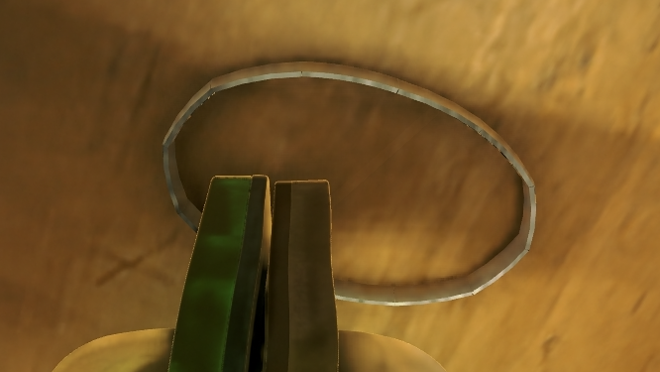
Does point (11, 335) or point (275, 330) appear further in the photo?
point (11, 335)

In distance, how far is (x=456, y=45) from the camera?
0.359 feet

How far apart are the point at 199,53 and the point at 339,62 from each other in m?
0.020

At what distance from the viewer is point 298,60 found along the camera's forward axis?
0.364ft

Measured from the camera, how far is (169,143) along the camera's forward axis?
113 mm

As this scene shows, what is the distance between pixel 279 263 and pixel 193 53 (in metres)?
0.039

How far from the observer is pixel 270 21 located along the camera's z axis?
0.108 m

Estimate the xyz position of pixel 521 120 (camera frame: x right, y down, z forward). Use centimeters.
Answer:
(2.8, -1.0, 11.6)

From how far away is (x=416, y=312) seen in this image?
137 mm

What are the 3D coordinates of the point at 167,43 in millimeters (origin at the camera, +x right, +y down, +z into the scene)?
(-23, -20, 110)

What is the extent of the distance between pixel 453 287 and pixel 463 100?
1.29 inches

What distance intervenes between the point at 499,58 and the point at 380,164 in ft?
0.078

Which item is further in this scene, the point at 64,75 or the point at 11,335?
the point at 11,335

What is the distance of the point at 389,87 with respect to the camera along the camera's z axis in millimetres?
108

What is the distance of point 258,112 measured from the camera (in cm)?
11.5

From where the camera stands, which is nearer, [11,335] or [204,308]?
[204,308]

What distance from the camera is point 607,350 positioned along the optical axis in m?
0.141
